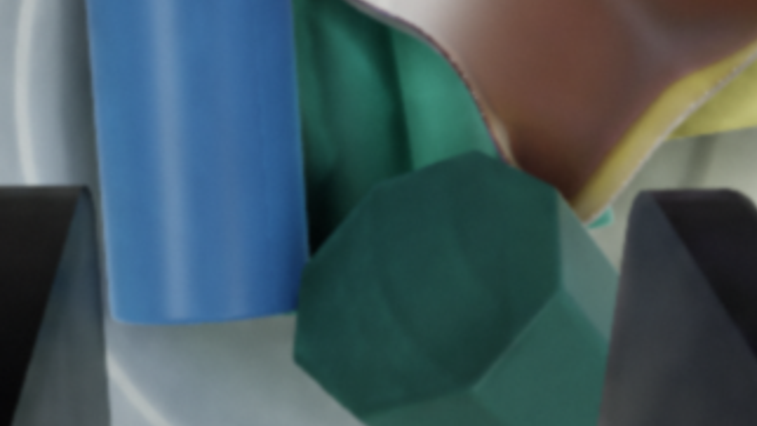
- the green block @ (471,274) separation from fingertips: 7.7cm
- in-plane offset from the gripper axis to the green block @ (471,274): right 2.0cm, down 3.3cm
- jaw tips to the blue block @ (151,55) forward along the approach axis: 8.8cm
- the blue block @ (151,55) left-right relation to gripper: left
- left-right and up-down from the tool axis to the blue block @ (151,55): left 2.0cm, down 1.2cm
